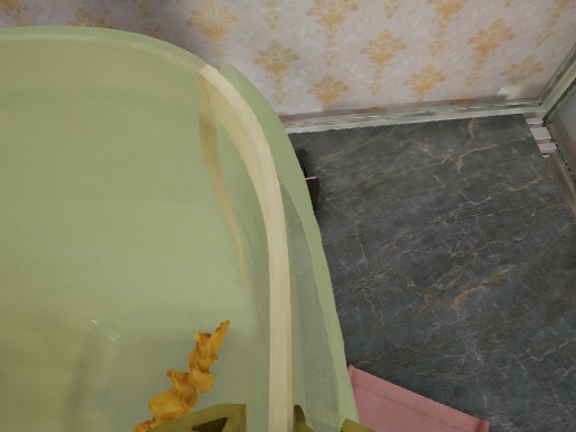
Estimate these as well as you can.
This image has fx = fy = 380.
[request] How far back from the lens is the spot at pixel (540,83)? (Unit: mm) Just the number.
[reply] 571
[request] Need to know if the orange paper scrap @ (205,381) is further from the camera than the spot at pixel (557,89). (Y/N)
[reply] N
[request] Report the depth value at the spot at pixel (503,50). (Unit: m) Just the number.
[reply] 0.510
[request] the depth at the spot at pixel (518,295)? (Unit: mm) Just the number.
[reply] 433
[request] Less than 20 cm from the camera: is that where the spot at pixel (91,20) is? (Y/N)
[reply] N
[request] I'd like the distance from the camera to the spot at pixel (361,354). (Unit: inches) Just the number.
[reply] 16.2
